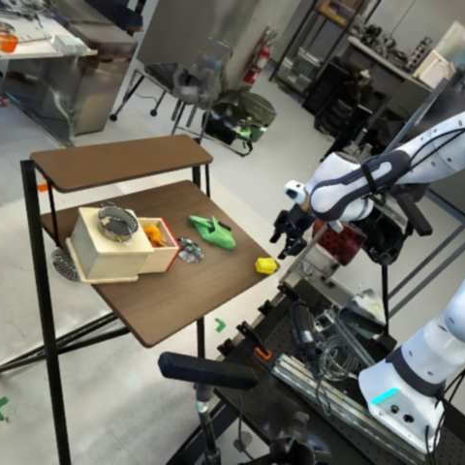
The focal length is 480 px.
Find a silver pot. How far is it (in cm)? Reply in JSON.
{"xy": [127, 222], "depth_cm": 118.0}
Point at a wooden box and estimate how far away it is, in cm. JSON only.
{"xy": [94, 263], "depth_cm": 110.1}
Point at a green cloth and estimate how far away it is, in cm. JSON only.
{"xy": [221, 237], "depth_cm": 145.8}
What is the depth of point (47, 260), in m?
2.107
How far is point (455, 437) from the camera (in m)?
1.297
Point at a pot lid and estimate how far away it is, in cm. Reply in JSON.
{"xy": [190, 251], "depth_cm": 139.8}
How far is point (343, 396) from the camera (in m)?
1.158
